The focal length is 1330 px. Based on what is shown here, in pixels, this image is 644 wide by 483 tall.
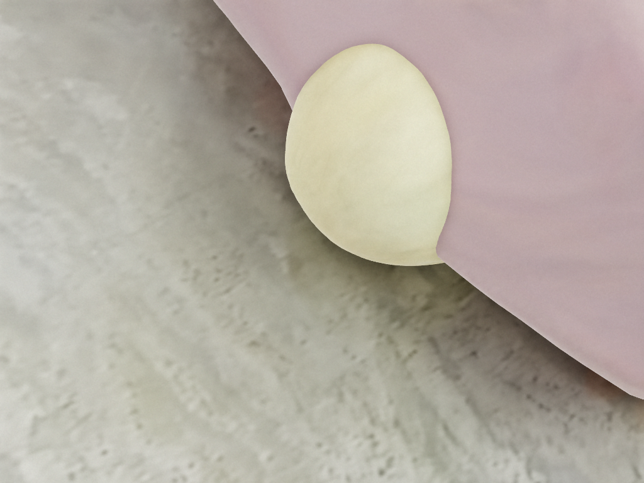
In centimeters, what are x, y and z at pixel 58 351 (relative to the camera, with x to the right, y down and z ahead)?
(-6.7, 2.8, 33.7)

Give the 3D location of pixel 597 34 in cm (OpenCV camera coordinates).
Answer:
(5.5, -4.1, 26.4)

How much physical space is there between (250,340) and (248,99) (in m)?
0.072

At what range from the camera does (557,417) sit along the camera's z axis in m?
0.330

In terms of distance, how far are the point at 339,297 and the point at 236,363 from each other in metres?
0.032

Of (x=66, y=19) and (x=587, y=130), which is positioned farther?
(x=66, y=19)

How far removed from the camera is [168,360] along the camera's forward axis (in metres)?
0.336

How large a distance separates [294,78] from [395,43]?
34 mm

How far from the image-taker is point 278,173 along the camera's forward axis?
0.360 meters

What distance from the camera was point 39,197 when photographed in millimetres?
356

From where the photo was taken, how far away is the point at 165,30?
0.381 m

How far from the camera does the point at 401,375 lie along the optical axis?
13.16 inches

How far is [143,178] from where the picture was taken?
359mm

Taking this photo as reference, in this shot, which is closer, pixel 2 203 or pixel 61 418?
pixel 61 418

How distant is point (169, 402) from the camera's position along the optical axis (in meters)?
0.331
